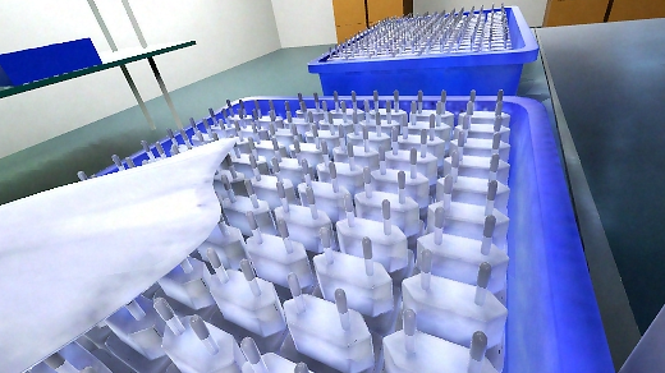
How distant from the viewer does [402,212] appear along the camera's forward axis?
6.08 inches

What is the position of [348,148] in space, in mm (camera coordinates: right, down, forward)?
(10, -24, 183)

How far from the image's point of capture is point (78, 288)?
0.099 meters

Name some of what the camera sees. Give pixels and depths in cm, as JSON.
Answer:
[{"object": "white sheet", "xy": [101, 238], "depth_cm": 11.1}]

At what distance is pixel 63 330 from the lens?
0.309 feet

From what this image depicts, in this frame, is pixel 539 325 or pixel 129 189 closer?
pixel 539 325

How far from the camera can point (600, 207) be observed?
244mm

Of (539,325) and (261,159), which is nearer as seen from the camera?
(539,325)

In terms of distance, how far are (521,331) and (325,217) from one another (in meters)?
0.104

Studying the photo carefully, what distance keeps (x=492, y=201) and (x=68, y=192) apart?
0.183 meters

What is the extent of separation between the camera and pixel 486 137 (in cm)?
21.2

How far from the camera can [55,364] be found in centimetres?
9.8

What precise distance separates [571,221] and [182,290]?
0.575 ft

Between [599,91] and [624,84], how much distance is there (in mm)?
43

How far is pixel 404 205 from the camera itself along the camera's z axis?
157mm

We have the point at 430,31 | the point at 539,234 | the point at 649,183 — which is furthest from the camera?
the point at 430,31

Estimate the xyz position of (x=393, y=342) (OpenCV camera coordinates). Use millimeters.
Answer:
(20, 51, 101)

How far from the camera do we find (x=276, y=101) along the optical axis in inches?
13.89
